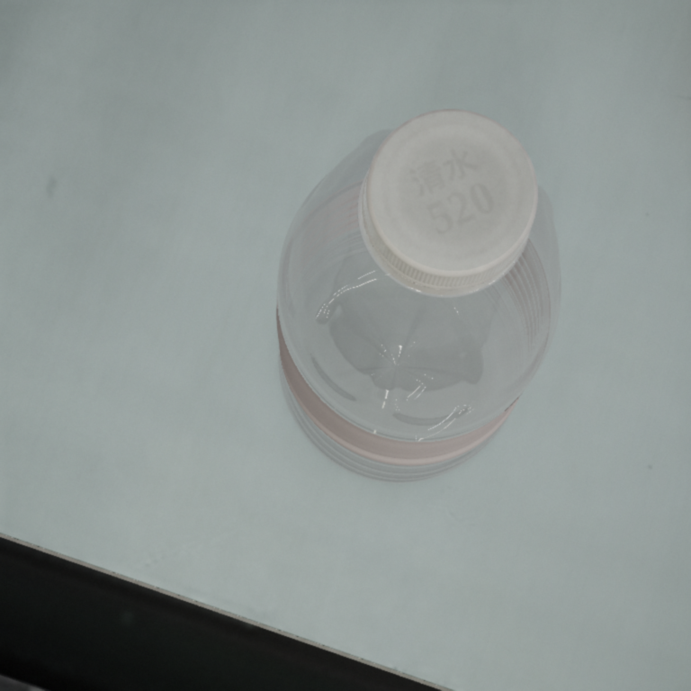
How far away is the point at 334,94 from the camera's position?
0.650 metres

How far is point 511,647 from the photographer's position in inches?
24.66

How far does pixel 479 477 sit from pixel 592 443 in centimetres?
3.3

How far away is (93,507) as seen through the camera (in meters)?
0.629

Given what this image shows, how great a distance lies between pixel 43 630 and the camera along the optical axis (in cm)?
64.1

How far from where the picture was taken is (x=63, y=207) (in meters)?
0.642

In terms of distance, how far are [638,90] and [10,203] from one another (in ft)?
0.600

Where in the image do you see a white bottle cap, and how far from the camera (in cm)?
(445, 180), 41.3 cm

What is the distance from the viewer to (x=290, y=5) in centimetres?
65.4

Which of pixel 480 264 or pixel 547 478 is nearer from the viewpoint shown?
pixel 480 264

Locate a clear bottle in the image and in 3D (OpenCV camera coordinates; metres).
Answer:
(447,362), at (0.021, 0.003, 0.457)

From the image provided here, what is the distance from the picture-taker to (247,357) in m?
0.637

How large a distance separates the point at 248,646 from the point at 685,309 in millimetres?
156

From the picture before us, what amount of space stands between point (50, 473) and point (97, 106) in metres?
0.106

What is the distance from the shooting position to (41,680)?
639 millimetres

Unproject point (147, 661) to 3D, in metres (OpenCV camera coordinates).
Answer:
(-0.056, 0.089, 0.641)

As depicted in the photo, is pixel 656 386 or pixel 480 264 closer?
pixel 480 264

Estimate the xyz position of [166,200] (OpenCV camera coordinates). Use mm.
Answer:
(-51, -41, 644)
